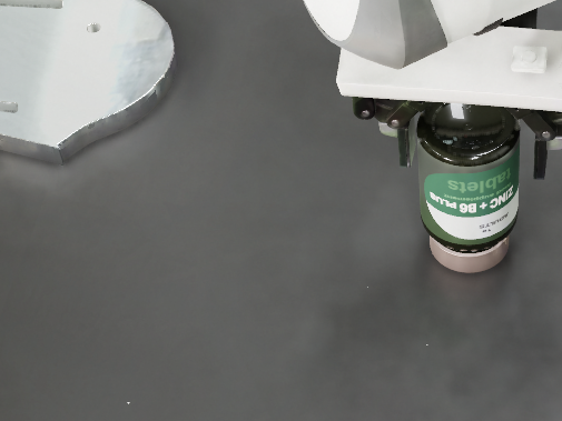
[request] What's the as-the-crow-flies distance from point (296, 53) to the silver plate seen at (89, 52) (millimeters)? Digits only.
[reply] 158
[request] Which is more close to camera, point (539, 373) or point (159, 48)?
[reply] point (539, 373)
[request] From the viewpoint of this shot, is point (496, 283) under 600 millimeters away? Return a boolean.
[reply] false
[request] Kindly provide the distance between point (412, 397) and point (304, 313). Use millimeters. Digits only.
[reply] 98
